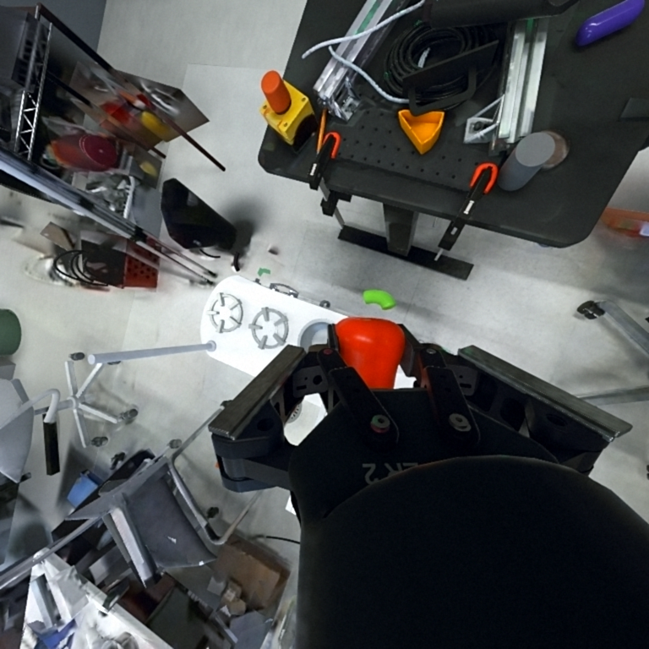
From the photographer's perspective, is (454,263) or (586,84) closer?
(586,84)

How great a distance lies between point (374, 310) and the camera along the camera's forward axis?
114.1 centimetres

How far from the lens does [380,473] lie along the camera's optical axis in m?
0.068

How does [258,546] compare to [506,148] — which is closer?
[506,148]

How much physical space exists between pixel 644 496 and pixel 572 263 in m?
0.905

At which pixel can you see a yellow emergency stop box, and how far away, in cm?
(281, 108), 41.1 cm

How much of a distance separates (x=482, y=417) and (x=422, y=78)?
1.611 feet

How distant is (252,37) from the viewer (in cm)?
128.0

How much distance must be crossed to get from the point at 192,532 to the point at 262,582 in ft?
2.174

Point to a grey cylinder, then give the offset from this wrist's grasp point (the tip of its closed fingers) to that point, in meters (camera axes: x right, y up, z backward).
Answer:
(531, 154), offset (0.248, 0.236, -0.144)

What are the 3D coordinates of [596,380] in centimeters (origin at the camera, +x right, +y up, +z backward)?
(104.2, -21.6, -91.9)

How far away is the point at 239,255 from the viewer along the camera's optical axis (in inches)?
52.63

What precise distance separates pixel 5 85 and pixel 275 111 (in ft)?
3.013

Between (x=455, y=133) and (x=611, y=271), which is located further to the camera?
(x=611, y=271)

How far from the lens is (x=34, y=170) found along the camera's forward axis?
701 millimetres

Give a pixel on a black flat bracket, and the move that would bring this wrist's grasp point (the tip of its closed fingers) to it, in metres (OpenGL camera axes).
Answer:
(448,69), offset (0.152, 0.379, -0.173)

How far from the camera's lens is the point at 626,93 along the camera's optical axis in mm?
341

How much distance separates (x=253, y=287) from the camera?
2.681 feet

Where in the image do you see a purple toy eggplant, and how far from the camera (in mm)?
(624,11), 320 mm

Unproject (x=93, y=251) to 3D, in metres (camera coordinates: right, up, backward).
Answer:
(-1.320, 0.418, -1.369)

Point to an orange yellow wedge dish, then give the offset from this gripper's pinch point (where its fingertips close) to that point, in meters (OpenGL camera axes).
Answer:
(422, 125), offset (0.135, 0.339, -0.222)

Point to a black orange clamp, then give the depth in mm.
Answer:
(327, 153), 438 mm

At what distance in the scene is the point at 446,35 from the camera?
0.390m
